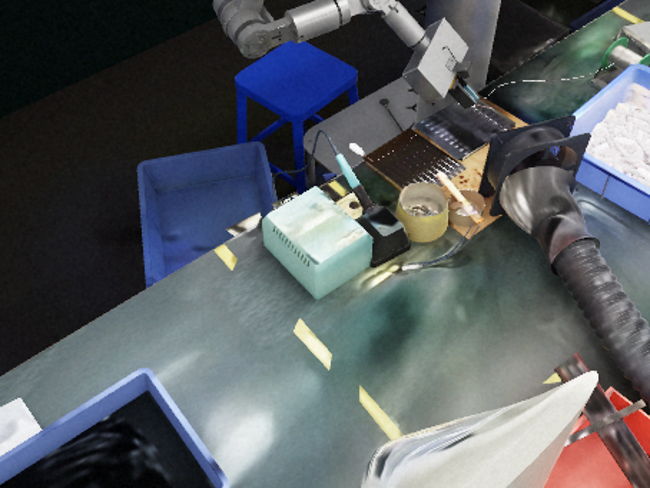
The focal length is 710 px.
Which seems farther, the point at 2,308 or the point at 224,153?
the point at 2,308

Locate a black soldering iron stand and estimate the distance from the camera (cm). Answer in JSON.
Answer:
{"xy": [382, 252], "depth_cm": 125.2}

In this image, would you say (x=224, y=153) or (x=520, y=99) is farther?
(x=224, y=153)

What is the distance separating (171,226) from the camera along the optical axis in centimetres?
172.3

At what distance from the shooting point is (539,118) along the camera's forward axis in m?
1.513

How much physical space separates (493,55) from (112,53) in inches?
65.94

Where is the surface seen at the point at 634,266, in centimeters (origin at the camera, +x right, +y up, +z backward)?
(54.1, -4.0, -125.9)

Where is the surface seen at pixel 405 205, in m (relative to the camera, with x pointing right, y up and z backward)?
(0.150, 0.072, -1.325)

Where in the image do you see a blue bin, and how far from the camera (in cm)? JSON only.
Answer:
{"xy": [647, 85], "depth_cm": 147.4}

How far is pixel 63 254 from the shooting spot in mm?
2266

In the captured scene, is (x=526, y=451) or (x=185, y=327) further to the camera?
(x=185, y=327)

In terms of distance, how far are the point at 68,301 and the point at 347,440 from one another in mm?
1363

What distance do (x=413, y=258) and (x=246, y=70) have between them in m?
1.070

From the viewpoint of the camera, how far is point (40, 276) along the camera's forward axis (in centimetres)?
220.9

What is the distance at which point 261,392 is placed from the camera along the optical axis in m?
1.119

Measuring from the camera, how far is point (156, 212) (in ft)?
5.667

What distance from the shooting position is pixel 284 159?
8.259ft

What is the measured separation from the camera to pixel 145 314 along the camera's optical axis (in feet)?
3.999

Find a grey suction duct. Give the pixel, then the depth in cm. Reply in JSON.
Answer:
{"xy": [639, 347], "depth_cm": 106.9}

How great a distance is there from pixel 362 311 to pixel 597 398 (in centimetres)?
39.1
